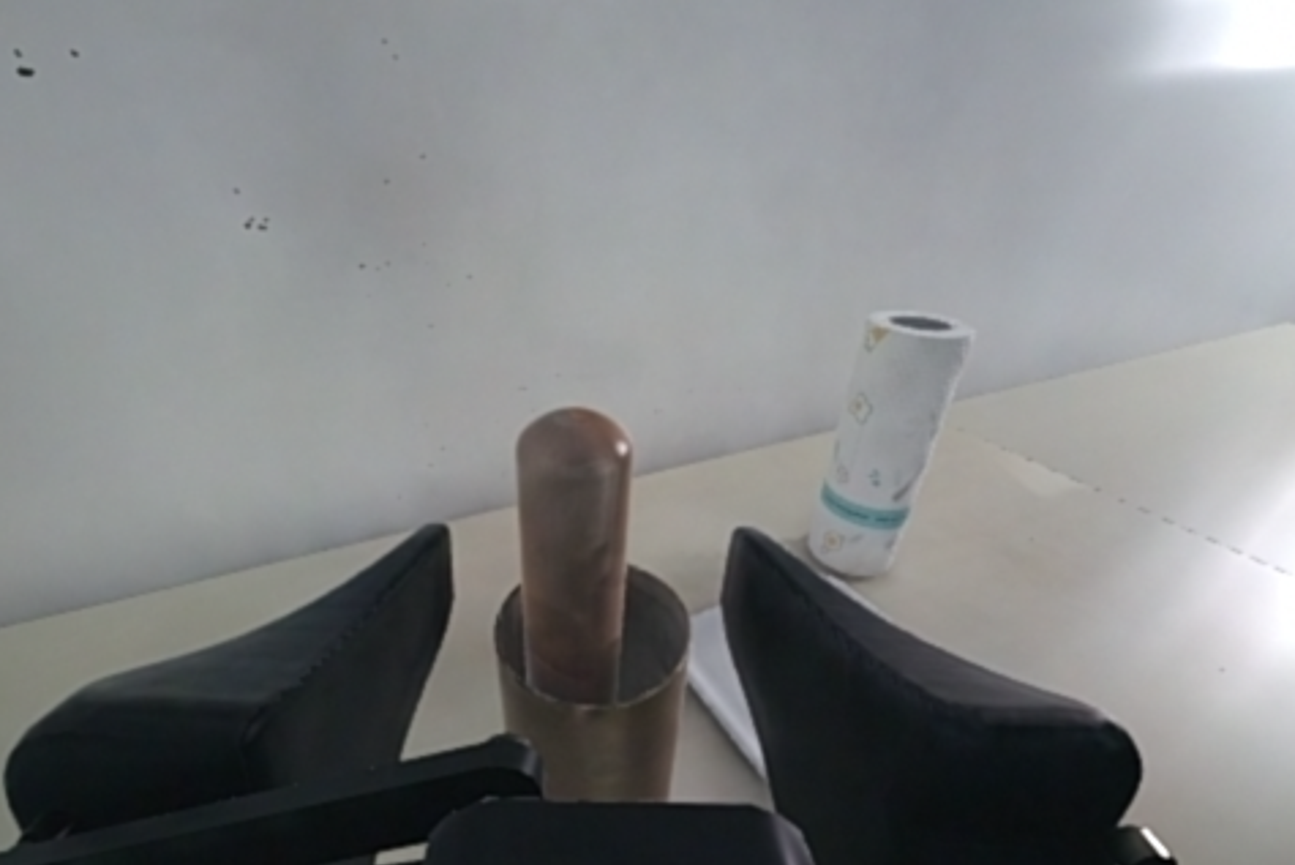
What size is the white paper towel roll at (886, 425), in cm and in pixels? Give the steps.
Physical span ≈ 25.0 cm
Edge pixels: (839, 569), (924, 314)
Span in pixels = sqrt((924 - 839)^2 + (569 - 314)^2) = 269 px
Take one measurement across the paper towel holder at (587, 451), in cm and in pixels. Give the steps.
Physical span ≈ 2.4 cm
Edge pixels: (520, 555), (627, 555)
Span in pixels = 627 - 520 = 107 px
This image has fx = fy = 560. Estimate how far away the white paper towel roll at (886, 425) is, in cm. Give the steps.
Distance from the camera = focal length * physical span / span in pixels = 560 * 25.0 / 269 = 52.0 cm
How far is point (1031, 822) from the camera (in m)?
0.059
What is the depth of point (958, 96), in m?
0.654
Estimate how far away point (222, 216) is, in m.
0.417
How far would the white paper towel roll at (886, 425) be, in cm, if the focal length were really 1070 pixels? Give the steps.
Distance from the camera = focal length * physical span / span in pixels = 1070 * 25.0 / 269 = 99.4 cm
